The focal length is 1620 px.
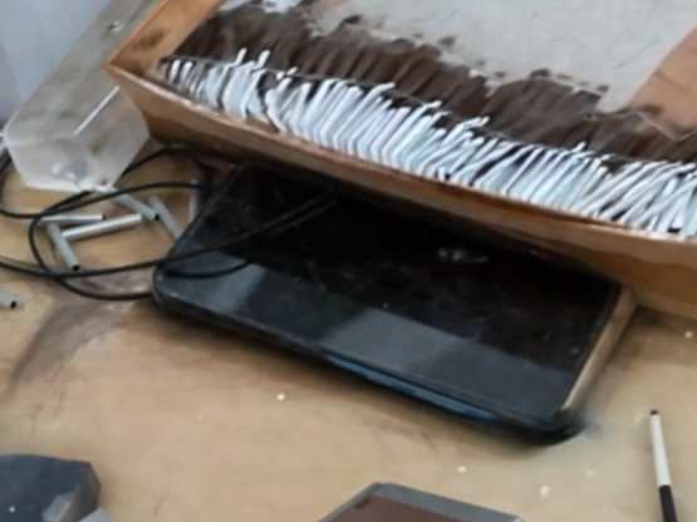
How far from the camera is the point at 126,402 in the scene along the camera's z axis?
0.611 metres

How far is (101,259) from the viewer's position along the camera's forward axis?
665 millimetres

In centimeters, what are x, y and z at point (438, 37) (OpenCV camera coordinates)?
(3.8, -9.3, 67.3)

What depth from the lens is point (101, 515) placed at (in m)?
0.391

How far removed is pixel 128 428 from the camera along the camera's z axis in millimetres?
602

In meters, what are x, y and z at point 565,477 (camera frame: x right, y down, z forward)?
(0.075, 0.075, 0.552)

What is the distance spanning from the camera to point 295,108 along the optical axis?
2.117ft

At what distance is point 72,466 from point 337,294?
0.117 m

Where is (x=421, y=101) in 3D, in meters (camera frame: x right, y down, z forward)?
(0.029, -0.063, 0.641)

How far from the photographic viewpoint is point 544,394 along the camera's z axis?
0.565 m

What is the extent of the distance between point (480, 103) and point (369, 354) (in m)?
0.114

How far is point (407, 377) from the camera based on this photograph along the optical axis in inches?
22.95

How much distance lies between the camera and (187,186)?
0.677 metres

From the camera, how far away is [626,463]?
0.551 m
